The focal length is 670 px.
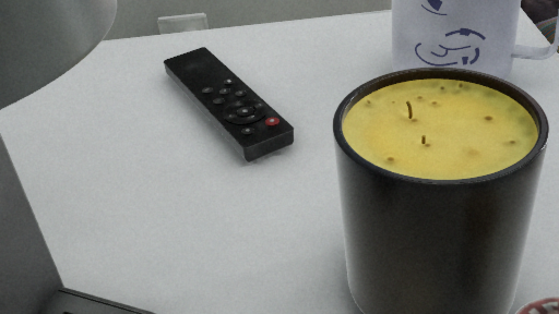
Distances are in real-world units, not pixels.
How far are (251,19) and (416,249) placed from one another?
830 mm

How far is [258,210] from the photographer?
405 mm

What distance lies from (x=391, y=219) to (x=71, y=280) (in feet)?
0.641

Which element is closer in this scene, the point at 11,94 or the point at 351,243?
the point at 11,94

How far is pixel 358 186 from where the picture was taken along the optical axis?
27.7cm

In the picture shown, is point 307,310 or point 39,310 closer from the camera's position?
point 39,310

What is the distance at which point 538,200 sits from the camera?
388 mm

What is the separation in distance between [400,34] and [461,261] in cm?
23.8

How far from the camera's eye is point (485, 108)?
30.5cm

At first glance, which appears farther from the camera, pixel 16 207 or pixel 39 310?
pixel 39 310

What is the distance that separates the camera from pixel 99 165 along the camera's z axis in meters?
0.460

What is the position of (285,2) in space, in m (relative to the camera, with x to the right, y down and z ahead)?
(0.009, -0.242, 1.044)

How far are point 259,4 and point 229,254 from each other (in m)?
0.730

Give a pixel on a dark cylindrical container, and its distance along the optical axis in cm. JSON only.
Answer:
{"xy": [468, 179], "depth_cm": 25.3}

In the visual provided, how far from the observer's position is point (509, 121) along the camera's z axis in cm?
29.5

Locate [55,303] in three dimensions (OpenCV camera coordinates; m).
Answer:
(-0.108, 0.070, 0.320)

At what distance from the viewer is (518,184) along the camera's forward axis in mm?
261

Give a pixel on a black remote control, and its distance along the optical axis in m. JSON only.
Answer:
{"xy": [195, 71], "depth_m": 0.524}

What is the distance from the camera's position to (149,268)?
37.4 cm
